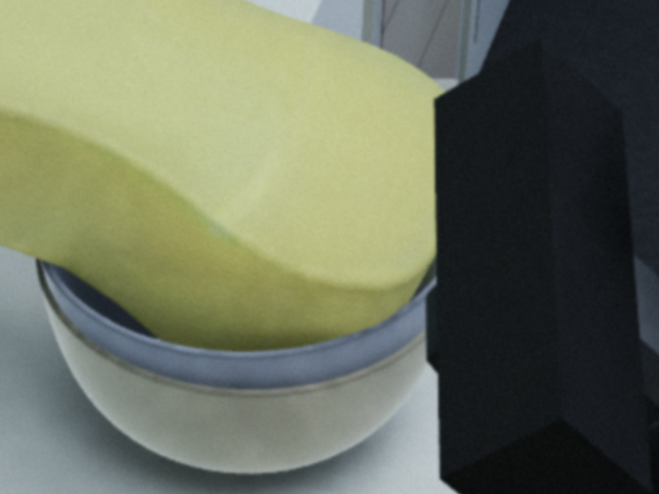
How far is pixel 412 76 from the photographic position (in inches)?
39.41

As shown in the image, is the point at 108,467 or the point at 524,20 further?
the point at 524,20

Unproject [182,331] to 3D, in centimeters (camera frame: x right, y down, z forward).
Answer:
(-4.9, 2.8, 95.3)

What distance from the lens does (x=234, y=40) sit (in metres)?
0.98

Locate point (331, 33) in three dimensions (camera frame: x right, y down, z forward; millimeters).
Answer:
(1, -75, 1001)

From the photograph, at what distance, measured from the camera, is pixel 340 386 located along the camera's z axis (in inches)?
37.40

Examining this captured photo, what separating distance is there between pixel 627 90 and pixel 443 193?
1.92 metres

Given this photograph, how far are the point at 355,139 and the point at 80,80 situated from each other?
9.7cm

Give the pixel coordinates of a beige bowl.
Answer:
[298, 421]

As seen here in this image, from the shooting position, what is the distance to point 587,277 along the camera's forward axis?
0.49 m

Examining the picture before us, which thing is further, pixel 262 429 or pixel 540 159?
pixel 262 429

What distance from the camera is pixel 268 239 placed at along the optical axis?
36.24 inches

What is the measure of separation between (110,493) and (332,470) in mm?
80

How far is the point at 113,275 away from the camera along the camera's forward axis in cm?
95.8

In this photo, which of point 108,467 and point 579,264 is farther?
point 108,467

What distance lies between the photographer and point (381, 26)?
196.3 centimetres

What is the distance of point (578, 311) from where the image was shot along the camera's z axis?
0.48 m

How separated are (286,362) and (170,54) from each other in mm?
114
